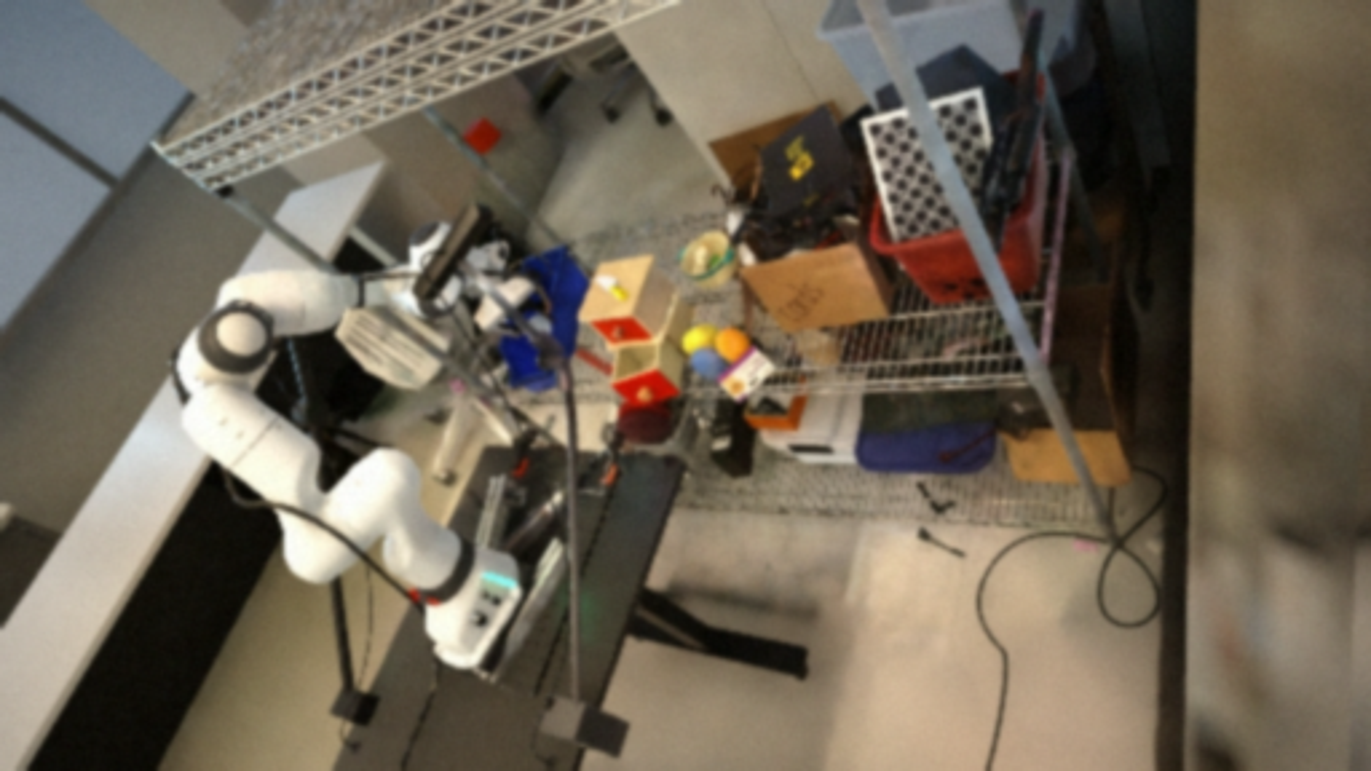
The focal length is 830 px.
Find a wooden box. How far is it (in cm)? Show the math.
Location: (643, 290)
Edges: (613, 347), (645, 257)
Size in the image = √((645 − 613)² + (347 − 257)²) = 96 px
True size ≈ 20.8 cm
Depth = focal length × true size ÷ size in the image = 830 × 20.8 ÷ 96 = 179.8 cm
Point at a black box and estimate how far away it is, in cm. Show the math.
Location: (820, 129)
Edges: (766, 192), (842, 141)
Size in the image = √((842 − 766)² + (192 − 141)²) = 92 px
True size ≈ 16.4 cm
Depth = focal length × true size ÷ size in the image = 830 × 16.4 ÷ 92 = 148.0 cm
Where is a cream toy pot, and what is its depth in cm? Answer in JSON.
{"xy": [689, 263], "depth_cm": 193.7}
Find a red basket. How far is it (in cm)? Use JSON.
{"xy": [1013, 161], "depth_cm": 118.7}
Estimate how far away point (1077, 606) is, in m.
1.806
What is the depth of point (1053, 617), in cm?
182.0
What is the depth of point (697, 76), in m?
2.529
